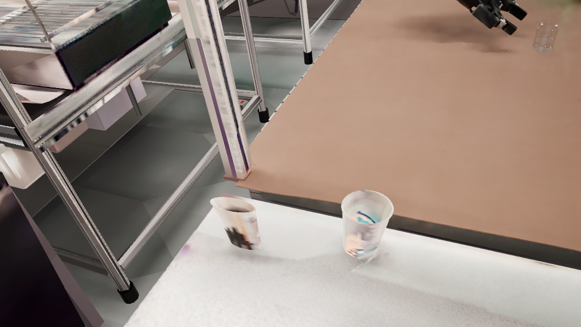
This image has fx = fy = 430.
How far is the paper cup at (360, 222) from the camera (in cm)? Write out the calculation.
Actual span ≈ 10.5 cm
Edges: (347, 253), (374, 191)
Apparent span = √((374 − 347)² + (253 − 191)²) = 68 px
Depth = focal length × actual span / apparent span = 430 × 10.5 / 68 = 66.4 cm
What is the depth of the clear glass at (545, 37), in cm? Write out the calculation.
Actual span ≈ 7.4 cm
Edges: (542, 53), (549, 22)
Apparent span = √((549 − 542)² + (53 − 22)²) = 32 px
Depth = focal length × actual span / apparent span = 430 × 7.4 / 32 = 99.4 cm
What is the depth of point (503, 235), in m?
0.636
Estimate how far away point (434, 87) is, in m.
0.978
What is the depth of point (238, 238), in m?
0.681
